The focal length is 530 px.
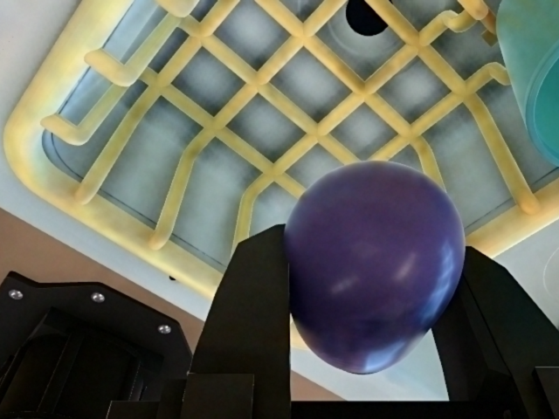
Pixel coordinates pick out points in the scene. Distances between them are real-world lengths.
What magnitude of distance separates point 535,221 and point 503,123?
4.4 cm

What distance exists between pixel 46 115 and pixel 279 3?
0.079 m

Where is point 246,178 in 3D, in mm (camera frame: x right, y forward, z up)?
(-14, 225, 13)

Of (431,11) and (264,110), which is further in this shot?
(264,110)

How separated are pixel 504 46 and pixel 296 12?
72 mm

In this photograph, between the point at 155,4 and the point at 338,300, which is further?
the point at 155,4

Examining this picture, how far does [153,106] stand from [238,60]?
0.044 metres

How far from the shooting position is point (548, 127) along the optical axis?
0.131m

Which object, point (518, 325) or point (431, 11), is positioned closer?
point (518, 325)

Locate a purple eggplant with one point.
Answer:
(370, 267)

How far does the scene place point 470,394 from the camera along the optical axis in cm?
10.1

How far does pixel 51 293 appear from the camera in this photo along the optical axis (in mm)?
353

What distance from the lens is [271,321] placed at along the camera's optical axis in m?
0.099

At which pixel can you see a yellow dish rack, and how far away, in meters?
(79, 54), 0.130 meters

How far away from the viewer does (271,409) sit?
0.088 meters

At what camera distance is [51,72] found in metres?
0.133

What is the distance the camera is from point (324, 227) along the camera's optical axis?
0.101m

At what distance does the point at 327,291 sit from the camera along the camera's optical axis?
102 mm

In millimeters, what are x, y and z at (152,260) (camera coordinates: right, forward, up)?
(-41, 173, -17)
